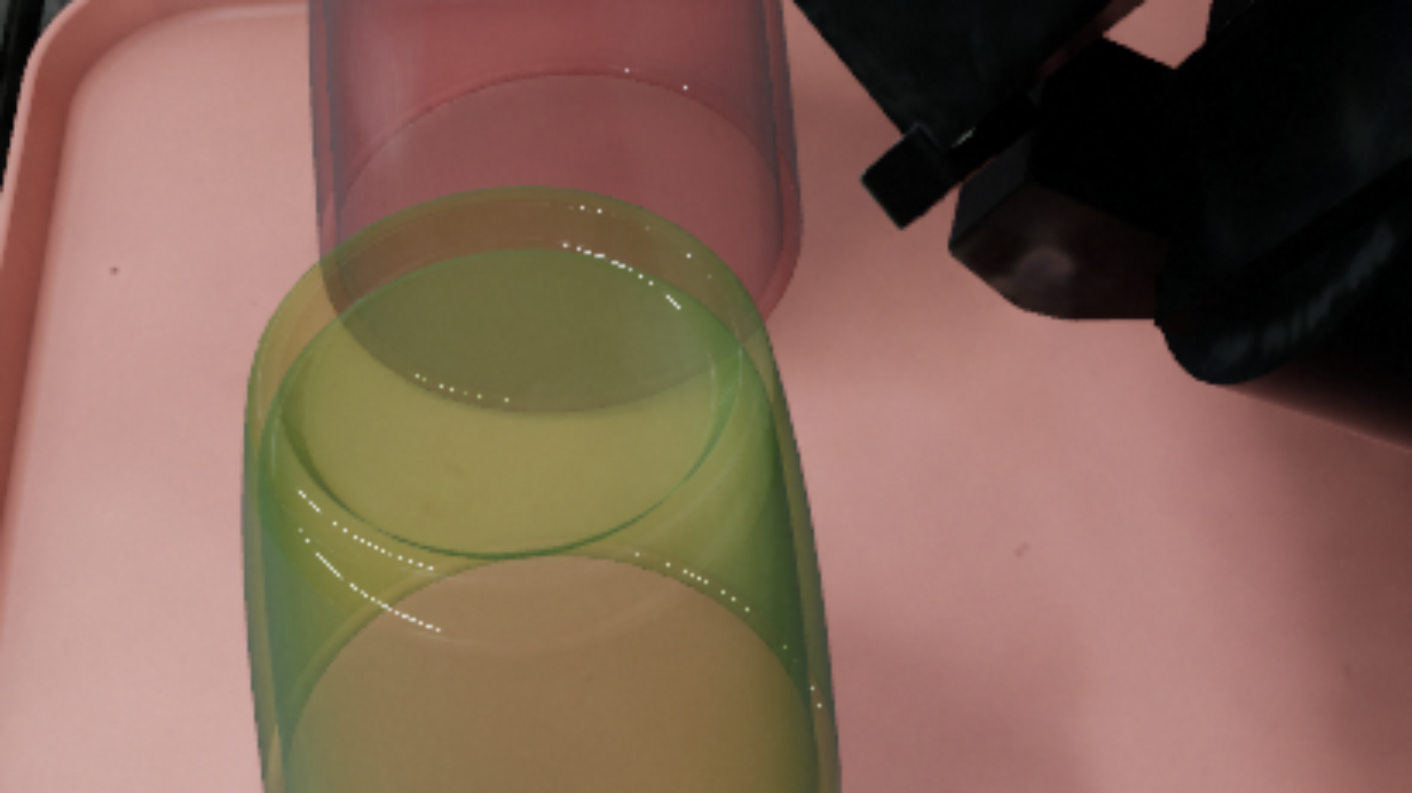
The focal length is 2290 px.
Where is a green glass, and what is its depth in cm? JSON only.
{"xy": [523, 502], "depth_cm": 26.1}
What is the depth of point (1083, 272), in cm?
23.9
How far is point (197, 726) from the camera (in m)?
0.353
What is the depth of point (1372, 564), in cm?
34.6
